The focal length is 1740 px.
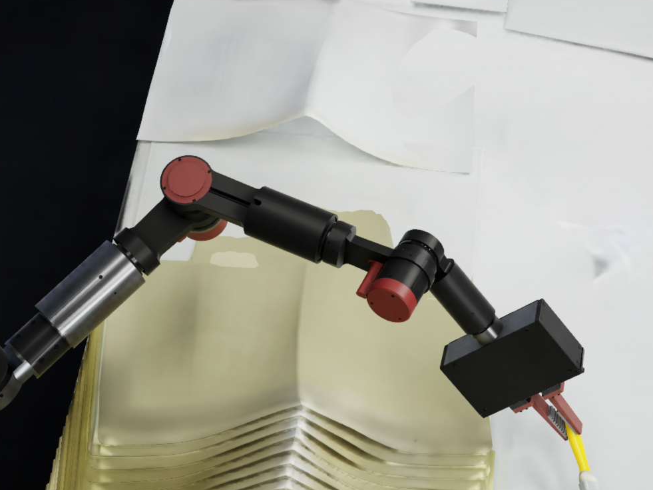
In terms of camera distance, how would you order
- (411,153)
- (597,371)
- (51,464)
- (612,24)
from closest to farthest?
(597,371)
(411,153)
(612,24)
(51,464)

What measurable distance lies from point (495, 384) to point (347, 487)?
8.23 inches

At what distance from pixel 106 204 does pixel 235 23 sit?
851 mm

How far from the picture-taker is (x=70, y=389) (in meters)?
3.060

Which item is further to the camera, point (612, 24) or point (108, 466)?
point (612, 24)

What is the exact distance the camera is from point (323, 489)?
1983 millimetres

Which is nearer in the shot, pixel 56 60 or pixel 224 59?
pixel 224 59

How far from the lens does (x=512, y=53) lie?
2624mm

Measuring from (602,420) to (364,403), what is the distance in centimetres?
29.6

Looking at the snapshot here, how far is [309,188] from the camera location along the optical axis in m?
2.399

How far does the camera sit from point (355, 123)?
2.469 meters

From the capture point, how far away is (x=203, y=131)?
2454mm

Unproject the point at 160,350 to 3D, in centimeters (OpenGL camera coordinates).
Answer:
(-20.8, -13.1, -216.4)

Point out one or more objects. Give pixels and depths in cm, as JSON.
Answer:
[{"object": "white sheet", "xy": [275, 45], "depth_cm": 259.3}]

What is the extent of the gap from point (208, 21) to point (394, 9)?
29.0 centimetres

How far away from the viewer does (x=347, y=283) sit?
7.433 feet

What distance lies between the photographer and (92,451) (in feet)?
6.731

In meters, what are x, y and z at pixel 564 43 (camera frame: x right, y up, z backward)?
(0.363, 0.307, -2.645)
